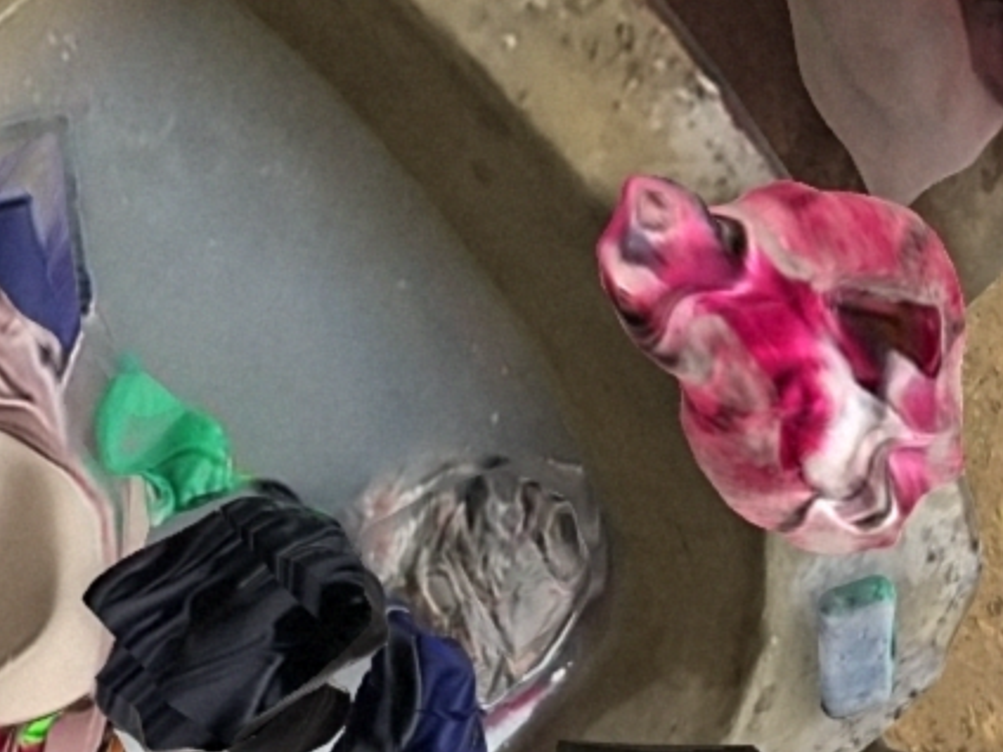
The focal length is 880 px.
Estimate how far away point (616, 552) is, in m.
0.38
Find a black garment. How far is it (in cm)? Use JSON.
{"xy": [263, 582], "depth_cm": 33.4}
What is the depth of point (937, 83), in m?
0.32
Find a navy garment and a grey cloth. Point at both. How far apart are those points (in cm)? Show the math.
Navy garment: at (27, 216), depth ~ 31.1 cm
Grey cloth: at (512, 611), depth ~ 37.7 cm
Offset across the image ~ 25.2 cm
Depth offset = 37.7 - 31.1 = 6.6 cm
Total distance = sqrt(offset across the image**2 + depth offset**2) = sqrt(25.2**2 + 6.6**2) = 26.0 cm
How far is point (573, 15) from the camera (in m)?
0.25
